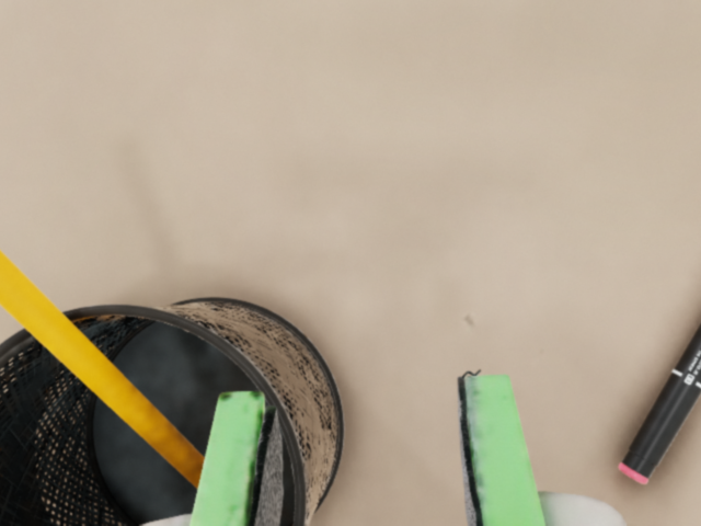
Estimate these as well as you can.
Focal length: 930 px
Where along the depth axis is the black highlighter pen located at x=691, y=364, counting from the camera? A rough figure will do.
11 inches
I want the one farther from the camera, the yellow pencil located at x=102, y=377 or pixel x=547, y=106.
Pixel x=547, y=106
Camera distance of pixel x=228, y=218? A rough figure will do.
12 inches
